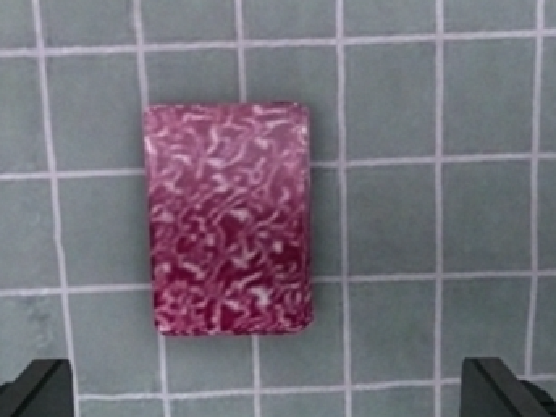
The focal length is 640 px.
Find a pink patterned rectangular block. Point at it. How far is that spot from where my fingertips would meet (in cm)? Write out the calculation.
Where the fingertips would meet: at (268, 387), depth ≈ 14.8 cm
Pink patterned rectangular block: at (201, 209), depth ≈ 24.3 cm
Forward = object depth − fingertip depth = 24.3 − 14.8 = 9.5 cm
Right of the fingertips ≈ -2.8 cm
Down from the fingertips ≈ -4.1 cm
Total distance = √(forward² + right² + down²) = √(9.5² + (-2.8)² + (-4.1)²) = 10.7 cm
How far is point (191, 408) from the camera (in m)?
0.271
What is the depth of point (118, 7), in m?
0.244
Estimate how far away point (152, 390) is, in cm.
27.0
